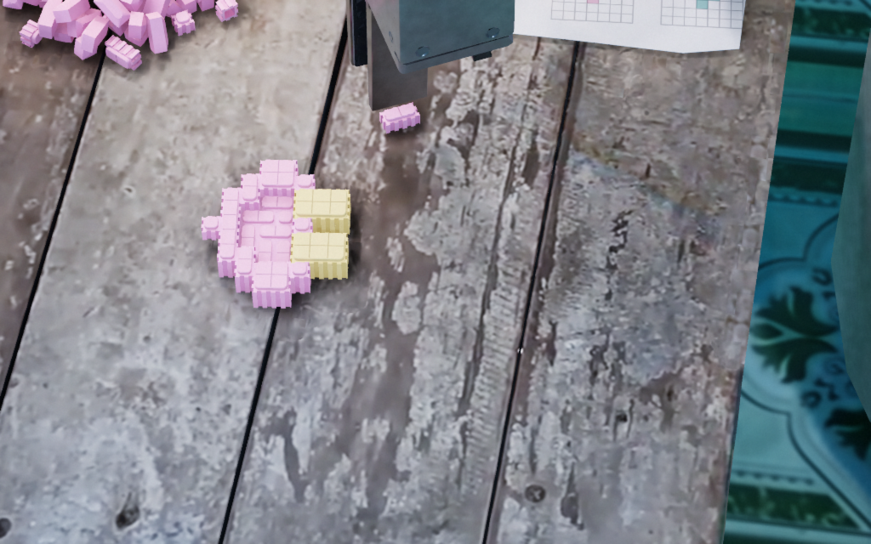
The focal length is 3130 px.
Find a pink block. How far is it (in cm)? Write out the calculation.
Pixel: (123, 56)
Edge pixels: (105, 42), (140, 64)
Size in the image = √((140 - 105)² + (64 - 42)²) = 41 px
Real size ≈ 1.7 cm
Depth = focal length × real size / size in the image = 3130 × 1.7 / 41 = 129.8 cm
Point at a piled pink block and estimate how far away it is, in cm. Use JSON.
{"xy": [74, 10], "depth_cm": 129.7}
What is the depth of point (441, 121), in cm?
128.5
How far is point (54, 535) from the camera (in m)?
1.170
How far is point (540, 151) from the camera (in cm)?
127.6
